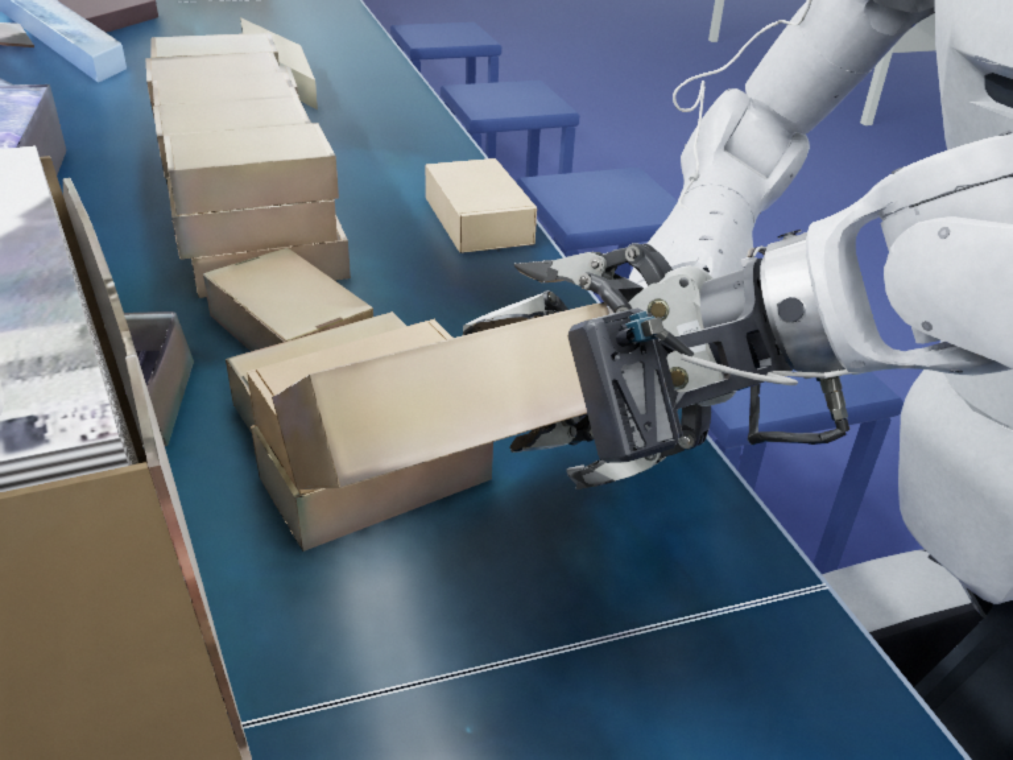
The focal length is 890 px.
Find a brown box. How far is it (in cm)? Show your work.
Position in the image: (453, 383)
Edge pixels: (436, 342), (466, 449)
Span in pixels = √((466 − 436)² + (449 − 342)²) = 111 px
Physical span ≈ 6.1 cm
Depth = focal length × physical span / span in pixels = 890 × 6.1 / 111 = 48.9 cm
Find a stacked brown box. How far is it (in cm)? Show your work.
Position in the image: (278, 219)
Edge pixels: (172, 219), (334, 201)
Span in pixels = √((334 − 172)² + (219 − 201)²) = 163 px
Physical span ≈ 18.8 cm
Depth = focal length × physical span / span in pixels = 890 × 18.8 / 163 = 102.7 cm
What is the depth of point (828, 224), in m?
0.442
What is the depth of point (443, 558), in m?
0.765
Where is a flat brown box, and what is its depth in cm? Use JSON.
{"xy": [259, 313], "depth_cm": 97.0}
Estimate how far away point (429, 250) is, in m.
1.235
